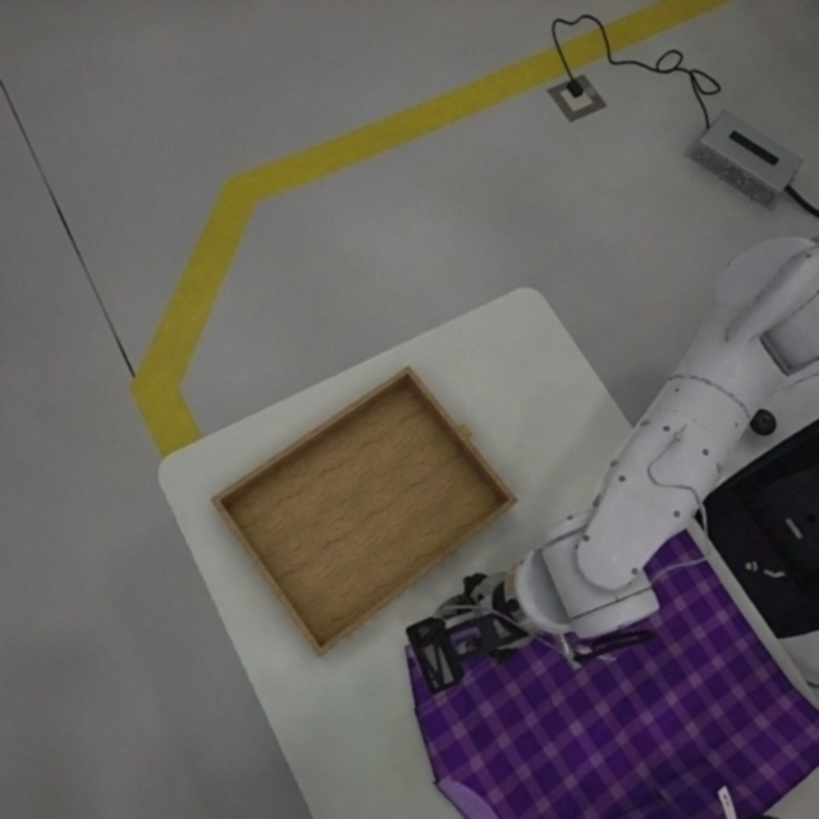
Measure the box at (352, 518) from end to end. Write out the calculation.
Physical size ≈ 30.7 cm
Endpoints: (265, 578), (468, 439)
Size in pixels = sqrt((468 - 265)^2 + (578 - 439)^2) = 246 px
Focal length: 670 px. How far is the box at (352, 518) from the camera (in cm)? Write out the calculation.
Depth = focal length * physical size / size in pixels = 670 * 30.7 / 246 = 83.6 cm
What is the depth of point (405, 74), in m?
1.87
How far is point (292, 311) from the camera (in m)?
1.64
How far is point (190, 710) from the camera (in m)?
1.36
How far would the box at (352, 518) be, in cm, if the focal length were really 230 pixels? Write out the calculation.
Depth = focal length * physical size / size in pixels = 230 * 30.7 / 246 = 28.7 cm
